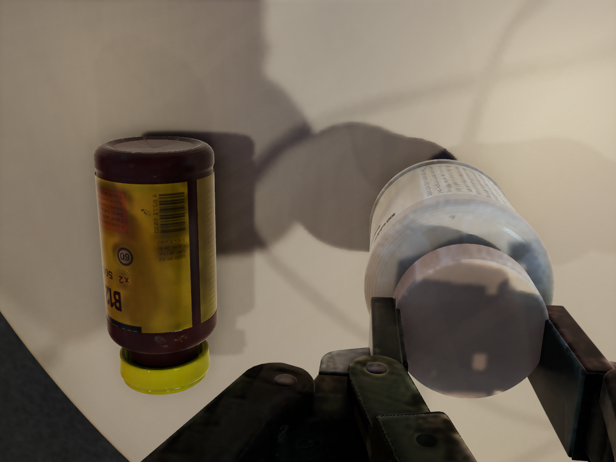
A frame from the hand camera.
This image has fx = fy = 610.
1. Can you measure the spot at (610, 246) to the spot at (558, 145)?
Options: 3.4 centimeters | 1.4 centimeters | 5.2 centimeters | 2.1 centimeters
5.2 centimeters
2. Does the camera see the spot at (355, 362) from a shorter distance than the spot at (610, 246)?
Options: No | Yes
Yes
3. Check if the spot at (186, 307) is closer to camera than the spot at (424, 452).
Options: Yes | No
No
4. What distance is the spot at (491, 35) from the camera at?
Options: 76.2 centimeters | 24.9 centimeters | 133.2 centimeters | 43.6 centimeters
24.9 centimeters
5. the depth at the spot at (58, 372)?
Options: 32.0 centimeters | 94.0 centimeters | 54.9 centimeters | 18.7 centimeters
32.0 centimeters
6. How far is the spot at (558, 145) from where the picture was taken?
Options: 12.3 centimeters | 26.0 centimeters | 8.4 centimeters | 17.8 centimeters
26.0 centimeters
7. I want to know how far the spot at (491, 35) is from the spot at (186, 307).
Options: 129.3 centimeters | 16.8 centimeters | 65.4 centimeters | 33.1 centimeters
16.8 centimeters
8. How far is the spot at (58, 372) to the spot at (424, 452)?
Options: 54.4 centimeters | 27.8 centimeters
27.8 centimeters
